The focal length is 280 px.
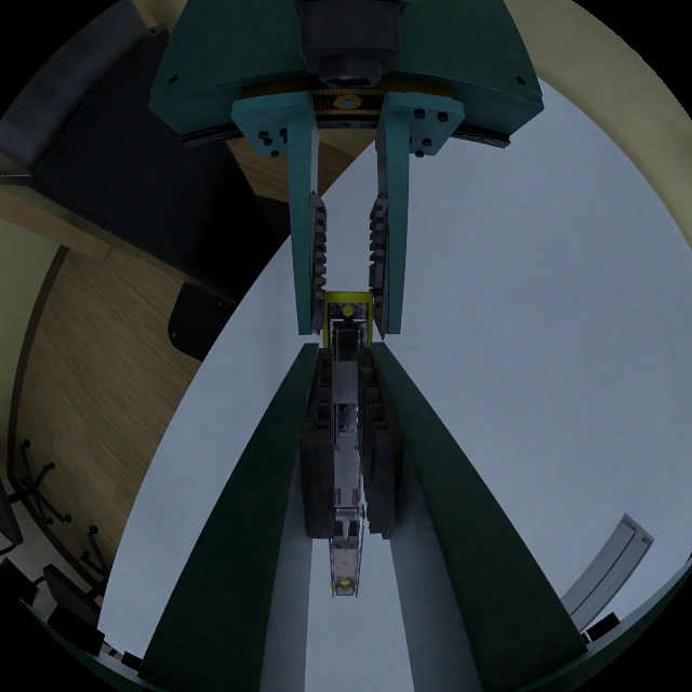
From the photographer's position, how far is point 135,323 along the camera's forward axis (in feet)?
3.368

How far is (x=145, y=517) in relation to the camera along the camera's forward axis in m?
0.278

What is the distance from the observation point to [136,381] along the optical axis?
1016 mm

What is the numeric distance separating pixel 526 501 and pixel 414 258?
1.123 feet

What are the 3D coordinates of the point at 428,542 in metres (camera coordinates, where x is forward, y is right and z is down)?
(0.022, 0.008, 0.019)

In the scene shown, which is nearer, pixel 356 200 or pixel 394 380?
pixel 394 380

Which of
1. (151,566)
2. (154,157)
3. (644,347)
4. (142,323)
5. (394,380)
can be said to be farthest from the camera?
(142,323)

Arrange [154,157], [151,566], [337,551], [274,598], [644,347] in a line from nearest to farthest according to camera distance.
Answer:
1. [274,598]
2. [337,551]
3. [154,157]
4. [151,566]
5. [644,347]

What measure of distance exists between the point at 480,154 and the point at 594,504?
0.568m

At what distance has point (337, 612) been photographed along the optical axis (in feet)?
0.904

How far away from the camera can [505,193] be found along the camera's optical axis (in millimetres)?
302

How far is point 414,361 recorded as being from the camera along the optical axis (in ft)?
0.956

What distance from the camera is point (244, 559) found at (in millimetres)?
18

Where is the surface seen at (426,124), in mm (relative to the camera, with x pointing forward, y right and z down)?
(77, 29, -79)

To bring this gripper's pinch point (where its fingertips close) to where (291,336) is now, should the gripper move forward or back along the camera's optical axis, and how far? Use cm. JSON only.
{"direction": "forward", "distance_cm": 21.1}

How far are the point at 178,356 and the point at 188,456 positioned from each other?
2.933ft

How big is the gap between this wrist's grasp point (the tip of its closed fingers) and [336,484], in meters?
0.042

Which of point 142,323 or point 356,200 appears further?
point 142,323

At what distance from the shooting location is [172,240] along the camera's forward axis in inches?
8.31

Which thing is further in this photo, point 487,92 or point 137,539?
point 137,539

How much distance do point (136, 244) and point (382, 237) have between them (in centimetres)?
21.1

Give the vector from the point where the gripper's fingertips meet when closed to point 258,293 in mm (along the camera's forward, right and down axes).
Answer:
(212, -93, -67)

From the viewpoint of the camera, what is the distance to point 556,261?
29.9 cm

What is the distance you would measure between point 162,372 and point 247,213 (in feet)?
3.242

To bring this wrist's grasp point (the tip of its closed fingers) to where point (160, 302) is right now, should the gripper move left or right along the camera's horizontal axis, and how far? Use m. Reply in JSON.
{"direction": "left", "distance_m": 0.794}

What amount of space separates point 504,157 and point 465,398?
1.136ft

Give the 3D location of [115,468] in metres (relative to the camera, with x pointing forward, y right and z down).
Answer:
(0.995, -1.149, 0.611)
